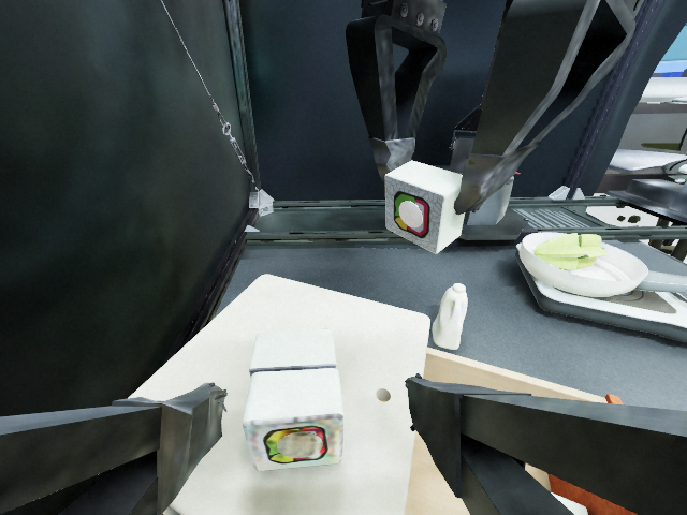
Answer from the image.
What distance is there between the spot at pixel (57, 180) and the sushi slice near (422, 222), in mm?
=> 220 millimeters or so.
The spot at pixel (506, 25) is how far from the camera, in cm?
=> That's 8.9 centimeters.
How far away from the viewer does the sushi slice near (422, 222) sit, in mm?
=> Roughly 148 millimeters.
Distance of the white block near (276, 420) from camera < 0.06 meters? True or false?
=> false
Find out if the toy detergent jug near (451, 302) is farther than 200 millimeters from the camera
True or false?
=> true
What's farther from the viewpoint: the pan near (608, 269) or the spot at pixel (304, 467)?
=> The pan near (608, 269), by depth.
